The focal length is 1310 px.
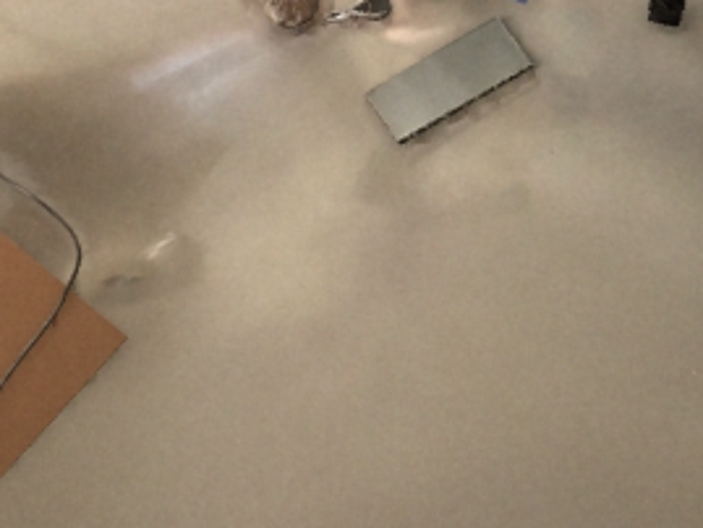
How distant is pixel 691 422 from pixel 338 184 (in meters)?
0.81

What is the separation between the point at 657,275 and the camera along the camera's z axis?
8.106 ft

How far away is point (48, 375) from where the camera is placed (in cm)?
251.1

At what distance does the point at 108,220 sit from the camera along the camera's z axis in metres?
2.62

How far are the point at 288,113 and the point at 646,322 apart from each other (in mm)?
830

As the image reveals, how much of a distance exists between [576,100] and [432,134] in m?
0.30

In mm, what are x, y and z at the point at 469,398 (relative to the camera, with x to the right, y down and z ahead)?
(216, 246, 2419)

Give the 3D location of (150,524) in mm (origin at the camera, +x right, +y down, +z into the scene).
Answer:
(-364, 469, 2391)

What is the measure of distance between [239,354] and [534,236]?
0.61 meters

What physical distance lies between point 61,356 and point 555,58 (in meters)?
1.15

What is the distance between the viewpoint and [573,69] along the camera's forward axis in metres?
2.65

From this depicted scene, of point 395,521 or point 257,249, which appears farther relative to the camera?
point 257,249

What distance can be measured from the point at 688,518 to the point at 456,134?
0.85m

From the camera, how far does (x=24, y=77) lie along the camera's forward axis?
2769 mm

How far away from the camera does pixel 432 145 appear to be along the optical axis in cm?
261.7

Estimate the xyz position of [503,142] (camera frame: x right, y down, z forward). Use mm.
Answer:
(303, -243, 2604)

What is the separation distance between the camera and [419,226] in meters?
2.56

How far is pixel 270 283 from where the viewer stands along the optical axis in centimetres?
254.0

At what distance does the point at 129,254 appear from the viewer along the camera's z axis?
2.59 m
